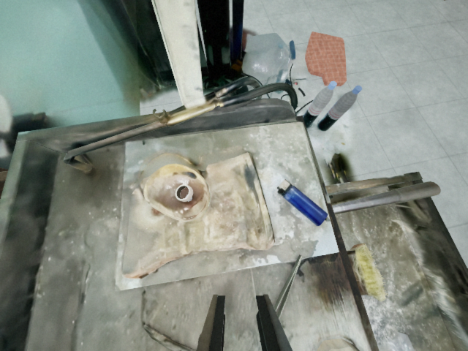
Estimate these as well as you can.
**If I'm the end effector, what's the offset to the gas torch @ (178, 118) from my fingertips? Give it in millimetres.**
left 86 millimeters; up 216 millimeters; forward 51 millimeters

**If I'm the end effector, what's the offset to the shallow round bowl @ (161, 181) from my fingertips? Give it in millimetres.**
left 107 millimeters; up 125 millimeters; forward 52 millimeters

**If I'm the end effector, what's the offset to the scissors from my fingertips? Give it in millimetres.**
left 82 millimeters; down 78 millimeters; forward 53 millimeters

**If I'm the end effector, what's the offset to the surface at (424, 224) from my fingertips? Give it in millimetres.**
right 371 millimeters; up 48 millimeters; forward 154 millimeters

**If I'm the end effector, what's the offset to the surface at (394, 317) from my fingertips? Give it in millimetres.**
right 296 millimeters; down 124 millimeters; forward 159 millimeters

